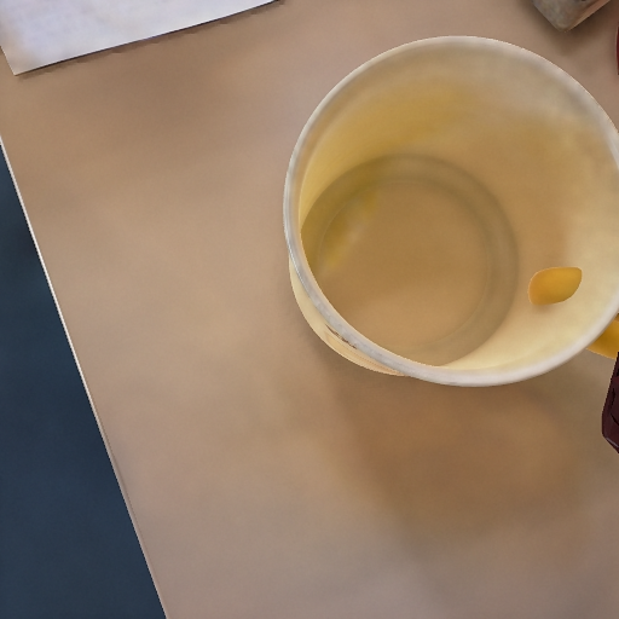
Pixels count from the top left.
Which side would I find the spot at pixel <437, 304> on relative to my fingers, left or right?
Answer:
right
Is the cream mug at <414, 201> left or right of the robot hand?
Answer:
right
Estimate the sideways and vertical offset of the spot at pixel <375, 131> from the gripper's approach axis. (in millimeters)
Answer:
30 mm to the right, 20 mm up
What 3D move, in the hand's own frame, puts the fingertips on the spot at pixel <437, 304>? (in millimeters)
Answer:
59 mm to the right, 48 mm down, 150 mm forward
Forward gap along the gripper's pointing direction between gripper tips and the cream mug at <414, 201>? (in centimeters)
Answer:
17.0 cm
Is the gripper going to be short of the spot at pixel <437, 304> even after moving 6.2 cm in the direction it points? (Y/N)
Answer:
Y
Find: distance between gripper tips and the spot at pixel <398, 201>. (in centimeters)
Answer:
17.6 cm
